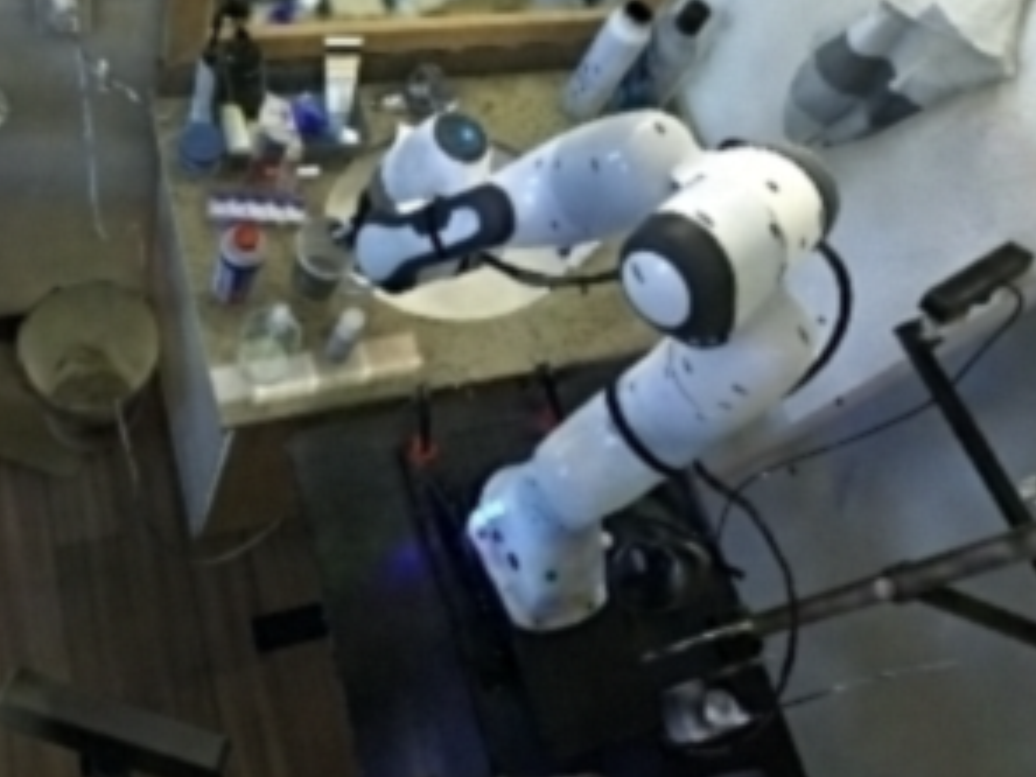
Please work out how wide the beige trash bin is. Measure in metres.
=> 0.25 meters
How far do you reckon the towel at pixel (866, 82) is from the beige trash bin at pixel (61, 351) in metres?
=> 1.59 meters
